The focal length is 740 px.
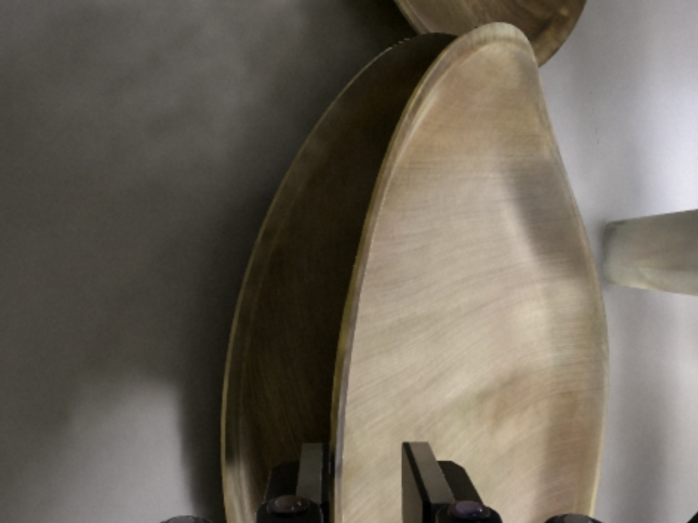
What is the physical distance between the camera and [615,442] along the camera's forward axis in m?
0.580

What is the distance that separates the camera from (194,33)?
20.2cm

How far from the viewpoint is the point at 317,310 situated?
0.245 metres

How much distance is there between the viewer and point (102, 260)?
0.177 metres

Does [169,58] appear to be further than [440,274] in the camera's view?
No

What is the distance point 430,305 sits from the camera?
26.7cm

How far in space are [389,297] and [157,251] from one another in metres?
0.078

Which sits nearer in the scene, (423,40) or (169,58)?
(169,58)

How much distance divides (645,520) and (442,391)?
488mm

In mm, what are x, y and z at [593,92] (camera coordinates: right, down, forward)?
(170, -118, 521)

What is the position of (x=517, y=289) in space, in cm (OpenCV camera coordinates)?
(7.9, 1.3, 34.8)

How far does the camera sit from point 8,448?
0.157 metres

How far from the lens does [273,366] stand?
0.737 feet

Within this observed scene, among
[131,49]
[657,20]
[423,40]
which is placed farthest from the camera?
[657,20]

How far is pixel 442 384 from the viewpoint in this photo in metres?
0.278

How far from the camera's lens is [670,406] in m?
0.758

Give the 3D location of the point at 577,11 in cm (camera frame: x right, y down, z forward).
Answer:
(11.4, -12.5, 37.4)

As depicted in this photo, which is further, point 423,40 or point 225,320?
point 423,40

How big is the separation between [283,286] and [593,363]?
0.705 feet

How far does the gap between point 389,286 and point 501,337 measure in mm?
113

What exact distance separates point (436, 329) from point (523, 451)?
108 millimetres

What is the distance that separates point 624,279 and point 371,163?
0.339 meters

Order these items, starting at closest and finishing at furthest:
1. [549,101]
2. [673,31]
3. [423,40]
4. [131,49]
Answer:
[131,49] → [423,40] → [549,101] → [673,31]
